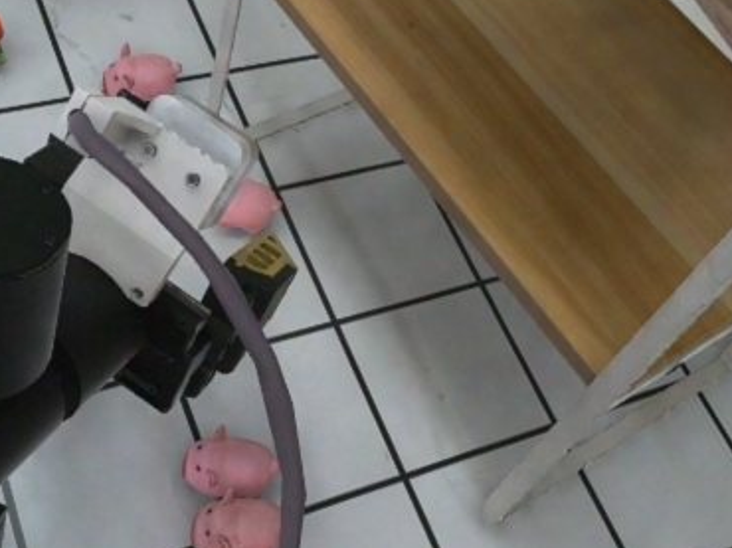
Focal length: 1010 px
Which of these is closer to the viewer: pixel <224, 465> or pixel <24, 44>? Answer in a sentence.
Pixel <224, 465> is in front.
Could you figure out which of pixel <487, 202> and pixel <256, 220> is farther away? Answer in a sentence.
Pixel <256, 220> is the farther one.
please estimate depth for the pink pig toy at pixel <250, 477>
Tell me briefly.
50.7 cm, roughly.
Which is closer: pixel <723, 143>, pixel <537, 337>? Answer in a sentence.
Pixel <723, 143> is closest.
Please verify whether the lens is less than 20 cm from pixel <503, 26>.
no
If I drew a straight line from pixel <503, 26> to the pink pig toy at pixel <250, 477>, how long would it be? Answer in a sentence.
They're about 26.2 cm apart.
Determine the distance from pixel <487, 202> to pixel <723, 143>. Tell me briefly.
~13.8 cm
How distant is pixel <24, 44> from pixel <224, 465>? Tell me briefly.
Somewhere around 32.3 cm.
